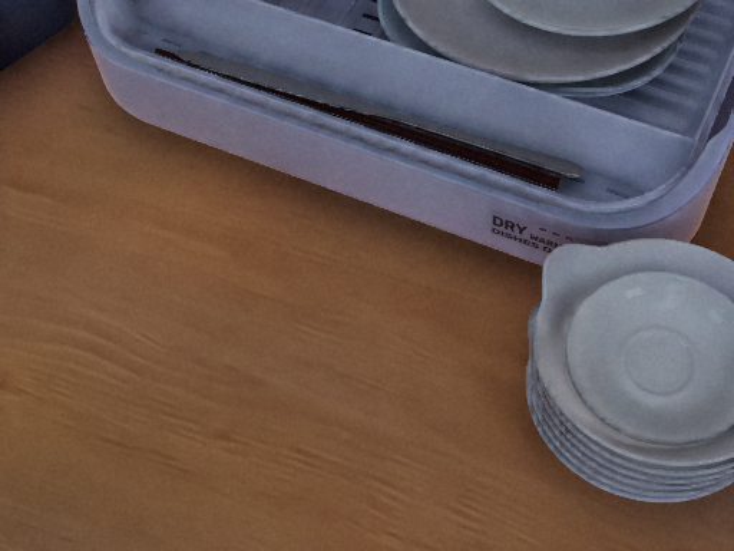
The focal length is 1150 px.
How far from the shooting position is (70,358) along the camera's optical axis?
61.6 centimetres

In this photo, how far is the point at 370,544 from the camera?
1.814ft

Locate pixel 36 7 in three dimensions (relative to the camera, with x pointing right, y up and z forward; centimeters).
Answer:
(-20.2, 16.3, 70.4)

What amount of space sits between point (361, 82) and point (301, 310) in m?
0.134

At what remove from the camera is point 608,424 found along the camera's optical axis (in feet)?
1.661

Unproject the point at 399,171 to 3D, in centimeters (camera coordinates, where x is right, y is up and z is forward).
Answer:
(1.7, 5.3, 59.0)

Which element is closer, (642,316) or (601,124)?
(642,316)

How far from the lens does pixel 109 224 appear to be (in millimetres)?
661

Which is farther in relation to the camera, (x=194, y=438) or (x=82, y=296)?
(x=82, y=296)

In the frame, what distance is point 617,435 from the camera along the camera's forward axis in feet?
1.650

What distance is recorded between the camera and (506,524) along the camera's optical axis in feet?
1.820

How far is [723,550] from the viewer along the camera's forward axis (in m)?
0.543

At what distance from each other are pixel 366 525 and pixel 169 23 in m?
0.323

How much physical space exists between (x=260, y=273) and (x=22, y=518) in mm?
178

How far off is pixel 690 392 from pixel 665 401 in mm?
12

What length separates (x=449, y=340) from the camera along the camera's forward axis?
61.0cm
